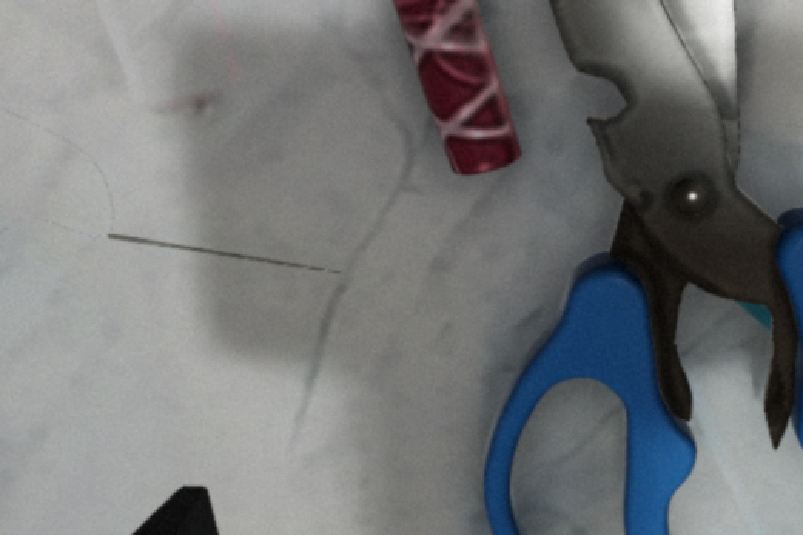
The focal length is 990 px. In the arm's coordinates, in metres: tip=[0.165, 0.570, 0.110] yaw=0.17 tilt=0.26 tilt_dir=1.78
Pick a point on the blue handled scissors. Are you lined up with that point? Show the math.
Blue handled scissors: at (691, 195)
Going straight down, the gripper lands at: (507, 247)
Error right in the image ≈ 0.036 m
Error up in the image ≈ 0.018 m
Image right, in the arm's axes = (cos(yaw), sin(yaw)) = (cos(0.17), sin(0.17)) = (0.986, 0.169)
Image up, in the arm's axes = (-sin(yaw), cos(yaw)) = (-0.169, 0.986)
Move = error right * image right + error up * image up = 0.036 * (0.986, 0.169) + 0.018 * (-0.169, 0.986) = (0.032, 0.024) m
Target = tip + move = (0.165, 0.570) + (0.032, 0.024) = (0.197, 0.594) m
Length of the move = sqrt(0.032^2 + 0.024^2) = 0.040 m
Lined up (within 0.02 m)? 0.040 >= 0.02, so no
